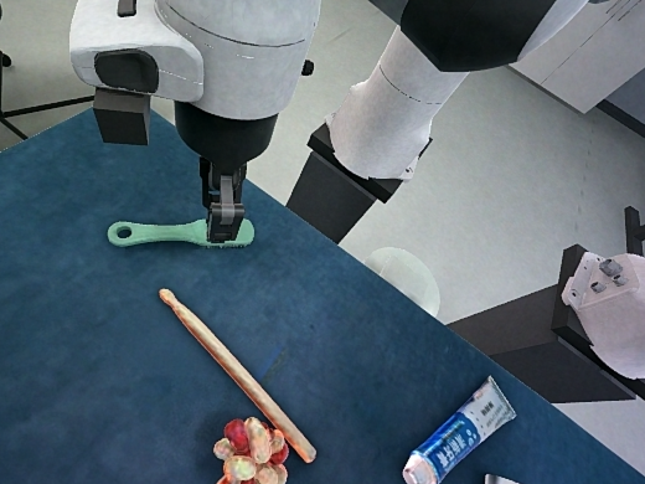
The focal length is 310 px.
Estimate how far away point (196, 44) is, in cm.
15.5
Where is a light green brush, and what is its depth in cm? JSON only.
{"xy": [184, 231], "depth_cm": 38.5}
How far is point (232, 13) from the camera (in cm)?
14.1
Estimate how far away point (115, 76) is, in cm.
16.8
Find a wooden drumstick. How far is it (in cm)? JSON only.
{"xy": [236, 366], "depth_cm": 33.5}
